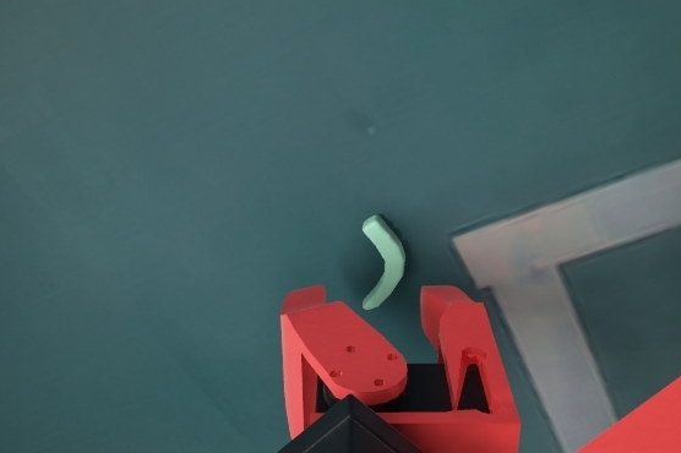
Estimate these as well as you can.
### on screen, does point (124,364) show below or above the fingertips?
Point (124,364) appears below the fingertips in the camera image.

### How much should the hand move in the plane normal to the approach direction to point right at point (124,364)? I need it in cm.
The in-plane displacement from the gripper axis to point (124,364) amounts to 7.8 cm to the left and 4.2 cm down.

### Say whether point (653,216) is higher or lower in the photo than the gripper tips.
In the photo, point (653,216) appears higher than the gripper tips.

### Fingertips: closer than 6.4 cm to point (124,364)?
No.

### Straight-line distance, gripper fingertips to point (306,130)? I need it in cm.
Around 4.7 cm to point (306,130).

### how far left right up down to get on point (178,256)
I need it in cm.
Translate 5.5 cm to the left and 0.1 cm up.

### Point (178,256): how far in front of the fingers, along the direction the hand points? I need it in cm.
2.1 cm.

